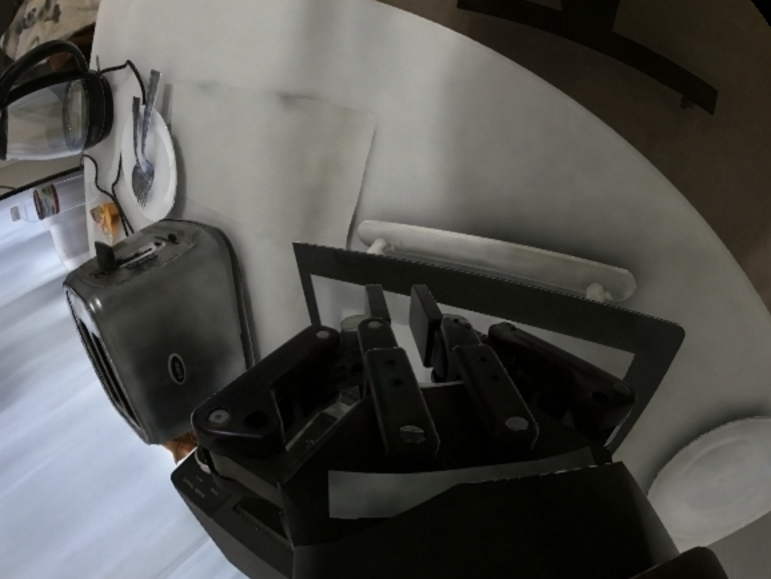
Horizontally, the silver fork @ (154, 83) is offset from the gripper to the left.
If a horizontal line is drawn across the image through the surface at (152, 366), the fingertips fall above it.
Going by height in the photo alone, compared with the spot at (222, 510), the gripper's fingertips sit higher.
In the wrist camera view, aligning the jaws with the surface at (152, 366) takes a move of 0.222 m left and 0.127 m down.
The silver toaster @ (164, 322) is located 0.265 m from the end effector's fingertips.
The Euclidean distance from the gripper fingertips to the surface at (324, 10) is 0.250 m.
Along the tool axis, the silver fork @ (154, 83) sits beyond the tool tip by 0.275 m.
